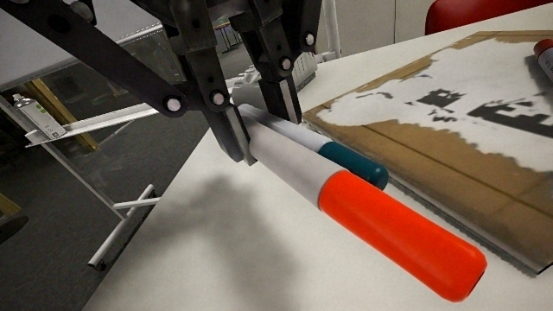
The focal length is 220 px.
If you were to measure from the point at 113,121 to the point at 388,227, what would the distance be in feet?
3.256

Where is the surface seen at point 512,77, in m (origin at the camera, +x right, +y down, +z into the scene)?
(0.209, -0.069, 0.193)

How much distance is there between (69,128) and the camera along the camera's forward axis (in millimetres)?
889

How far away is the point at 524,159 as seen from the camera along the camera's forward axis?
0.412 feet

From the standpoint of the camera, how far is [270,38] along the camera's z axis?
0.106m

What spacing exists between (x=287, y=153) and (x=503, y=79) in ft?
0.751

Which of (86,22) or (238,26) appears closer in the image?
(86,22)

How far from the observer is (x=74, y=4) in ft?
0.225

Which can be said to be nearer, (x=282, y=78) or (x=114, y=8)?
(x=282, y=78)

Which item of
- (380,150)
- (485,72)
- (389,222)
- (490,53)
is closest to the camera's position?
(389,222)

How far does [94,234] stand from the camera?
54.64 inches

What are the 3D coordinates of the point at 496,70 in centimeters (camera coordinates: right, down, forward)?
(21.1, -8.2, 21.0)

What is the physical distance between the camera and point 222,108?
0.106 m

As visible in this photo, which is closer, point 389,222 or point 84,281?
point 389,222

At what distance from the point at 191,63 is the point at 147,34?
71.1 centimetres

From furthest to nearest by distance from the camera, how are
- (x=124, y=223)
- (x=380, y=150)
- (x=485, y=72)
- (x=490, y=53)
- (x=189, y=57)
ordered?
1. (x=124, y=223)
2. (x=490, y=53)
3. (x=485, y=72)
4. (x=380, y=150)
5. (x=189, y=57)

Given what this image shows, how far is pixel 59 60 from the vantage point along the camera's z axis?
0.717m

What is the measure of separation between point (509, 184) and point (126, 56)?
0.189 m

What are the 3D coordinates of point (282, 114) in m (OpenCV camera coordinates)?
(0.004, -0.025, 0.131)

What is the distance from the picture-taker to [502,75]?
200mm

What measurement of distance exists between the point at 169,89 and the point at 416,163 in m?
0.152

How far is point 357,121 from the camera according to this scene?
0.680ft

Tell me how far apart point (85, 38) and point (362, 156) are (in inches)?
4.20
